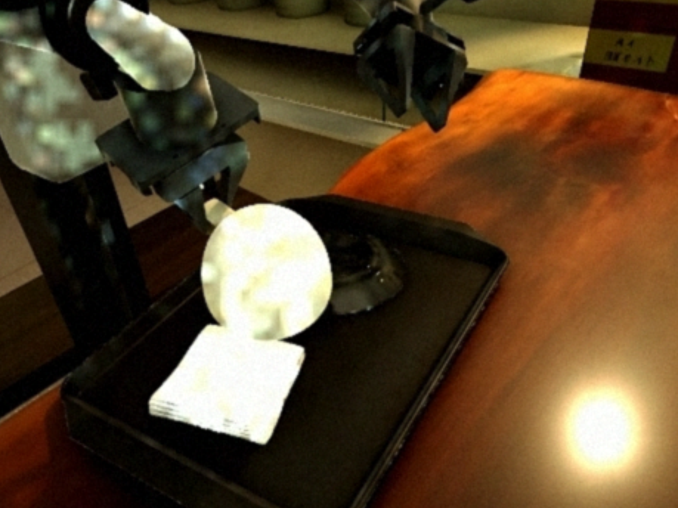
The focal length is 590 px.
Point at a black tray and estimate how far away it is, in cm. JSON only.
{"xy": [324, 455], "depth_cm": 47.1}
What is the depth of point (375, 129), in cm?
167.6
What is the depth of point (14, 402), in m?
0.973
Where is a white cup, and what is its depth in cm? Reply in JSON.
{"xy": [259, 285], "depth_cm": 40.7}
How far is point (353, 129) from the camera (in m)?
1.691
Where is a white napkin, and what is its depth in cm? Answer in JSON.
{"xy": [219, 384], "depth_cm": 52.4}
